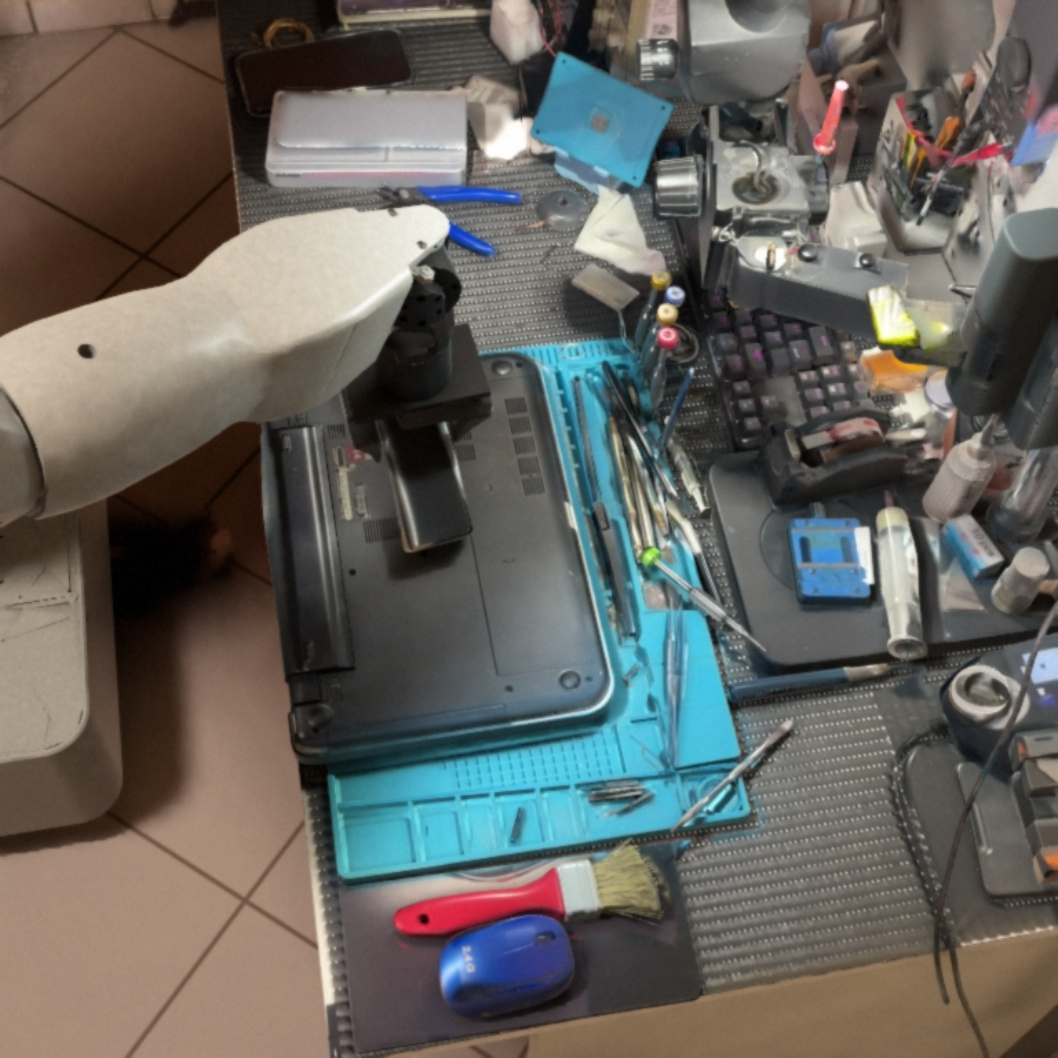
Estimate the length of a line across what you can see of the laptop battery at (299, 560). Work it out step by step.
Real span ≈ 5.3 cm
Edge pixels: (270, 565), (338, 555)
Apparent span = √((338 − 270)² + (565 − 555)²) = 69 px
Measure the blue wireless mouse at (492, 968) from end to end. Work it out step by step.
Real span ≈ 9.1 cm
Edge pixels: (439, 982), (571, 949)
Apparent span = √((571 − 439)² + (982 − 949)²) = 136 px
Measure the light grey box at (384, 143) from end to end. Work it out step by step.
Real span ≈ 18.3 cm
Edge pixels: (267, 143), (467, 143)
Apparent span = 467 − 267 = 200 px
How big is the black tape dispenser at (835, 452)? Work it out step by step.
Real span ≈ 9.9 cm
Edge pixels: (762, 468), (885, 442)
Apparent span = √((885 − 762)² + (468 − 442)²) = 126 px
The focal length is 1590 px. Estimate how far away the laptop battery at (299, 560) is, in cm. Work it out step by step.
Depth = focal length × real span / apparent span = 1590 × 5.3 / 69 = 122.1 cm
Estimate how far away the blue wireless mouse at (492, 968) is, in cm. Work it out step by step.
Depth = focal length × real span / apparent span = 1590 × 9.1 / 136 = 106.4 cm
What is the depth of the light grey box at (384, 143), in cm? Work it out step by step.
Depth = focal length × real span / apparent span = 1590 × 18.3 / 200 = 145.5 cm
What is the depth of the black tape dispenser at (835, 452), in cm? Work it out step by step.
Depth = focal length × real span / apparent span = 1590 × 9.9 / 126 = 124.9 cm
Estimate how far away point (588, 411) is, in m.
1.338
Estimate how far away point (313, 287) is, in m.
0.968
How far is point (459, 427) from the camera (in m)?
1.233
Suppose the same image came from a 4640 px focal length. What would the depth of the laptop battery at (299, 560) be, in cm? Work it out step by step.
Depth = focal length × real span / apparent span = 4640 × 5.3 / 69 = 356.4 cm
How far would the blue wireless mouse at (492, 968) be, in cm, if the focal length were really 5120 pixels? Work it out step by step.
Depth = focal length × real span / apparent span = 5120 × 9.1 / 136 = 342.6 cm
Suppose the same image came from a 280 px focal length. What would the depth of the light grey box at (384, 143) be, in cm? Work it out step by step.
Depth = focal length × real span / apparent span = 280 × 18.3 / 200 = 25.6 cm
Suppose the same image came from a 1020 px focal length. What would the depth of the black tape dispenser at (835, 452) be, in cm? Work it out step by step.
Depth = focal length × real span / apparent span = 1020 × 9.9 / 126 = 80.1 cm
